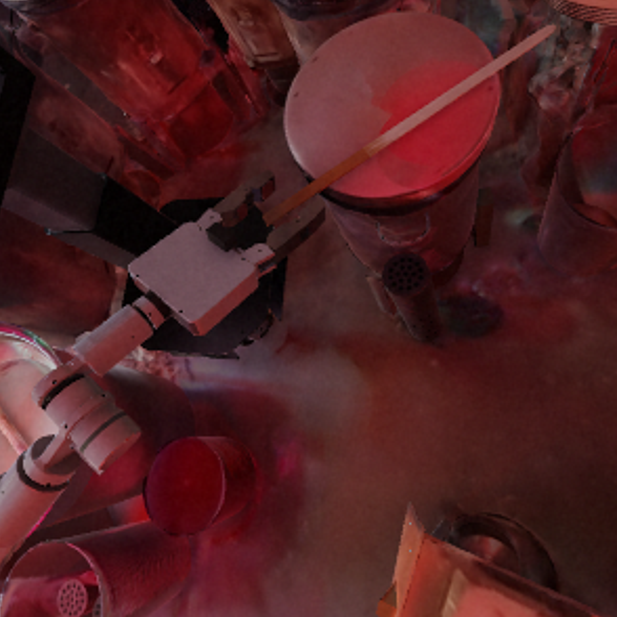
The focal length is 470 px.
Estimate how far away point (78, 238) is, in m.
1.042
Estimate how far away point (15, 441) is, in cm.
111.0
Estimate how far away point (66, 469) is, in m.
0.606
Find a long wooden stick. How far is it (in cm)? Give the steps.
Position in the image: (269, 219)
Edge pixels: (264, 221), (556, 26)
Apparent span = sqrt((556 - 264)^2 + (221 - 26)^2) = 351 px
True span ≈ 59.3 cm
Depth = focal length * true span / apparent span = 470 * 59.3 / 351 = 79.4 cm
